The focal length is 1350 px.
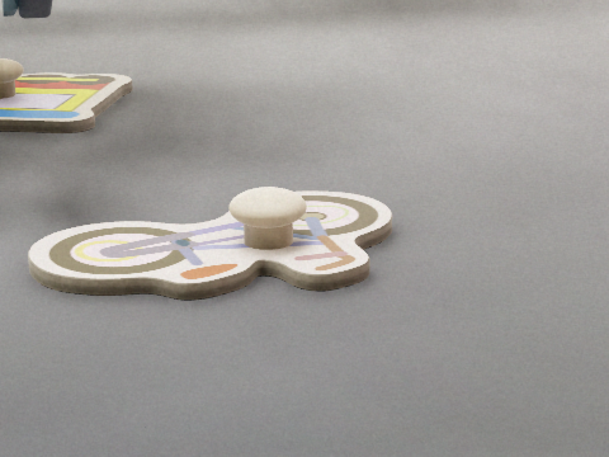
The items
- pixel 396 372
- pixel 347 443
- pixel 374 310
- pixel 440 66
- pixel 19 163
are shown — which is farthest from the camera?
pixel 440 66

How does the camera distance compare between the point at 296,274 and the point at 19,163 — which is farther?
the point at 19,163

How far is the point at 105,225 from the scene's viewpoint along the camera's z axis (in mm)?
254

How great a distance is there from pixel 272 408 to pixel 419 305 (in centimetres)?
4.4

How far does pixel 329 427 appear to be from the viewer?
0.181 m

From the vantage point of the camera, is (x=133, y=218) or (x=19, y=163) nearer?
(x=133, y=218)

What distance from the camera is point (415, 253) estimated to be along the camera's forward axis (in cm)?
24.6

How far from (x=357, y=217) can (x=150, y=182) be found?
2.23 inches

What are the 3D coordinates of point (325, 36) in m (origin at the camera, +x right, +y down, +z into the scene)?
(0.007, -0.065, 0.456)

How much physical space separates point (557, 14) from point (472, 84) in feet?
0.413

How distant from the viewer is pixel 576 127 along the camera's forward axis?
1.095 ft

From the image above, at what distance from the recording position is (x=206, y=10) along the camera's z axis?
0.509 metres

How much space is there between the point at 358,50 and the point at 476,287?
0.702 ft

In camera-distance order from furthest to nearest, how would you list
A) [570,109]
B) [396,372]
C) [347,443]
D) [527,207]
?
[570,109], [527,207], [396,372], [347,443]

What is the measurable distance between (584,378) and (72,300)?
0.281ft

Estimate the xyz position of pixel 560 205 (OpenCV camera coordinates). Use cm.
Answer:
(5.2, -0.5, 27.3)

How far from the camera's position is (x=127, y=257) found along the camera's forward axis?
237mm

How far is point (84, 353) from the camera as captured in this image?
0.205 m

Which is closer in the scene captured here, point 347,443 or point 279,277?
point 347,443

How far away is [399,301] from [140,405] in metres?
0.054

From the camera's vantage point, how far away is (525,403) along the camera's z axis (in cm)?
18.7

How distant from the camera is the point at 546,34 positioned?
1.492ft

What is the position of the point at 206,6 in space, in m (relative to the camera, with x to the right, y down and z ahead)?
(-0.038, -0.085, 0.518)
